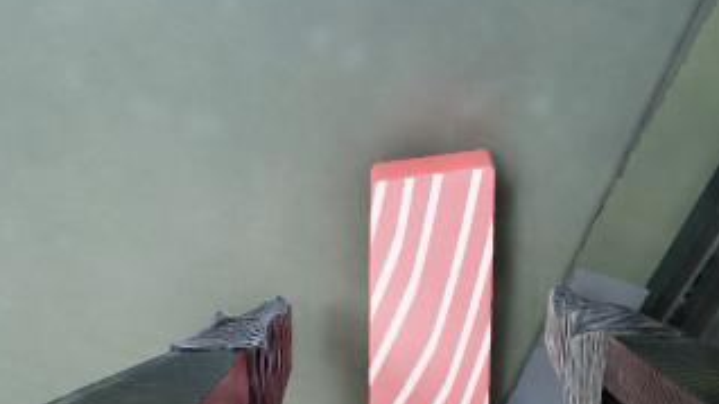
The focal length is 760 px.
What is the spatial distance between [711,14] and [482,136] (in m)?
0.04

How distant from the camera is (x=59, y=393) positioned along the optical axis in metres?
0.17

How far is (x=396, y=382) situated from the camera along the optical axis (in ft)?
0.51

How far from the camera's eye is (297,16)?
0.14 meters

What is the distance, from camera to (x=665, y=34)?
0.14 m

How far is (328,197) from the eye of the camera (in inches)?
5.98

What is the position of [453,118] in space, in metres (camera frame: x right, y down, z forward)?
(0.018, -0.016, 0.145)

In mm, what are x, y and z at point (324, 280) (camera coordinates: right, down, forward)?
(-7, 17, 159)

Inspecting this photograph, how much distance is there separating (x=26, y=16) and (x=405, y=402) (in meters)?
0.10

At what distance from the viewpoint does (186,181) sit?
151mm

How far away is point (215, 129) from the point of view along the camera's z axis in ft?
0.48

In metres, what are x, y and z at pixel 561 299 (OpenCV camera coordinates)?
(0.036, 0.018, 0.136)

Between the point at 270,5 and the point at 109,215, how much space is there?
0.05 m

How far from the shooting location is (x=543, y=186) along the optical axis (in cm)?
15.0

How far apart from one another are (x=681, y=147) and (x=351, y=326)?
0.08 m

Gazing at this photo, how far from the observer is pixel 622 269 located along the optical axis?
0.512 feet
